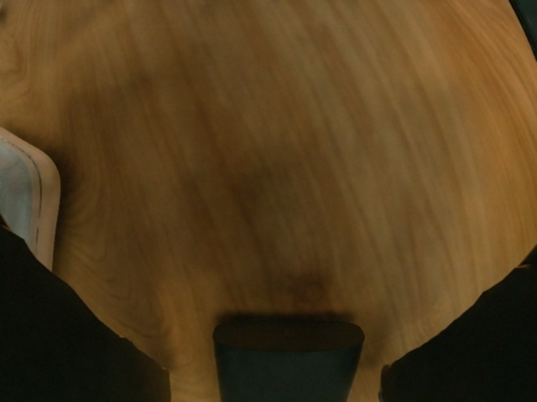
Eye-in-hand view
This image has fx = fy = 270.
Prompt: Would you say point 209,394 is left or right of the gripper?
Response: left

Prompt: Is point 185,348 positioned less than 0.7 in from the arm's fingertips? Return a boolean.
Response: false

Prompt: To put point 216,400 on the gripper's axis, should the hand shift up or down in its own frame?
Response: down

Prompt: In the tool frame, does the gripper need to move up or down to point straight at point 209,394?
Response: down

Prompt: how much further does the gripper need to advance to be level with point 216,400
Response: about 1.6 cm

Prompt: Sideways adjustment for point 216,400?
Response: left: 2.1 cm

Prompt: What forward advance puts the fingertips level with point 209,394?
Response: about 1.5 cm

